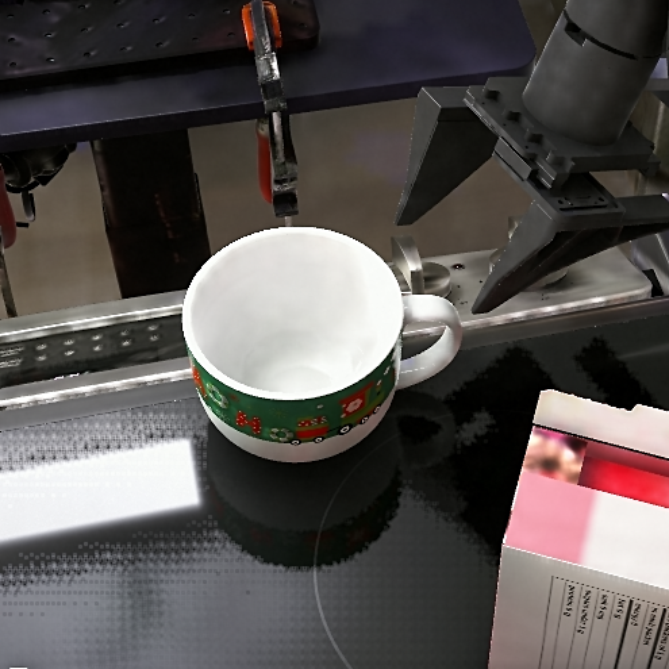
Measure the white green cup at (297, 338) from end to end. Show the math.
Physical size ≈ 12.9 cm
Edge pixels: (209, 416), (385, 262)
Size in the image = √((385 - 209)² + (416 - 262)²) = 234 px
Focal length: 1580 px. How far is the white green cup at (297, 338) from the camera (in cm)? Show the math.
Distance from the camera = focal length · physical size / size in the image = 1580 · 12.9 / 234 = 87.1 cm
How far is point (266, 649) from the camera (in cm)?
83.1
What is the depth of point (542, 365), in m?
0.956
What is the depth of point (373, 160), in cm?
234.6
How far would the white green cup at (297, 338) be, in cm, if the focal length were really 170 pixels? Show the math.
Distance from the camera = focal length · physical size / size in the image = 170 · 12.9 / 234 = 9.4 cm
